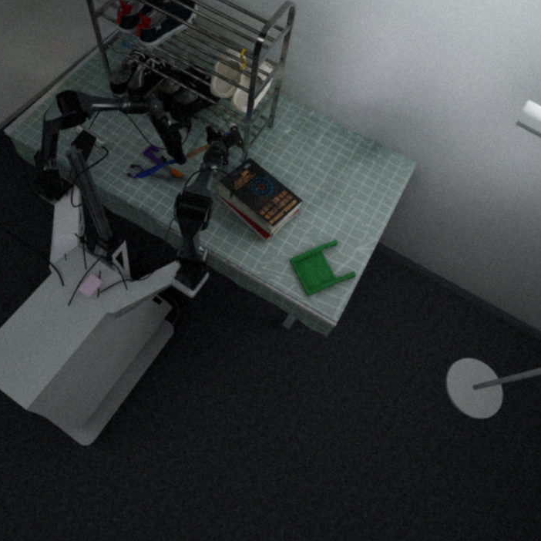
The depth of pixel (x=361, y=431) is 2.23 metres.
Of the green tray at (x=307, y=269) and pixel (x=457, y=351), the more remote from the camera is pixel (x=457, y=351).
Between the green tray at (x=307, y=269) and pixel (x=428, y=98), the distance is 0.74 metres.
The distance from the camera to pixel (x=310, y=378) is 2.28 metres.
